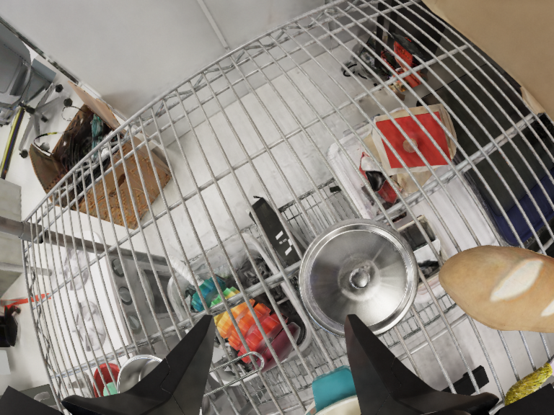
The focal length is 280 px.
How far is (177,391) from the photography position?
0.080 meters

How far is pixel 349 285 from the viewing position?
215 millimetres

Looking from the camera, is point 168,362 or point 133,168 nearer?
point 168,362

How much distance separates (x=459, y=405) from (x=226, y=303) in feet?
0.689

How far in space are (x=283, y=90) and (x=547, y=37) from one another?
1090mm

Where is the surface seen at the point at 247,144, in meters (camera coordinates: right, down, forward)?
(-0.122, -0.258, 1.131)

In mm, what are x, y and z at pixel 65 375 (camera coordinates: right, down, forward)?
(-320, 255, 289)

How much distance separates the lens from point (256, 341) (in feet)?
1.804

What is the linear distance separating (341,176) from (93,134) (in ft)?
3.096

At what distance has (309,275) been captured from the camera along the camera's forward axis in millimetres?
227

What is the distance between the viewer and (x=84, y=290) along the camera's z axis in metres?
0.284

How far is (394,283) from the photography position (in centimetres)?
20.7

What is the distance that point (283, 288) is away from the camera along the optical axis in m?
0.676

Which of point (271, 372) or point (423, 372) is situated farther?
point (423, 372)

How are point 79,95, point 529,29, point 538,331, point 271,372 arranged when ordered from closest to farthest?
point 538,331
point 529,29
point 271,372
point 79,95

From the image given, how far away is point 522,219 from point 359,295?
0.612m

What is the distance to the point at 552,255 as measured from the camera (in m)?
0.547
